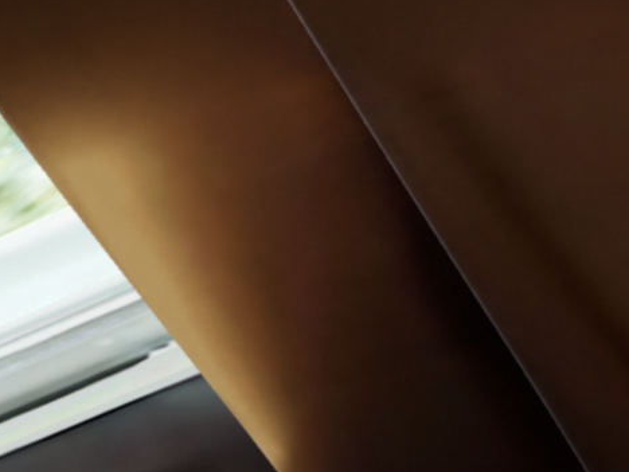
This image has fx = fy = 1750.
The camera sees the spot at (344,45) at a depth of 78.6 centimeters.
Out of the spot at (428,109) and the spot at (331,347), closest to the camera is the spot at (428,109).
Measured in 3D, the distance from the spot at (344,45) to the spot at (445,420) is 27.6 centimeters.
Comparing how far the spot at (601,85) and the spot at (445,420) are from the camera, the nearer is the spot at (601,85).
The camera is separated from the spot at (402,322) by 94.2 centimeters.
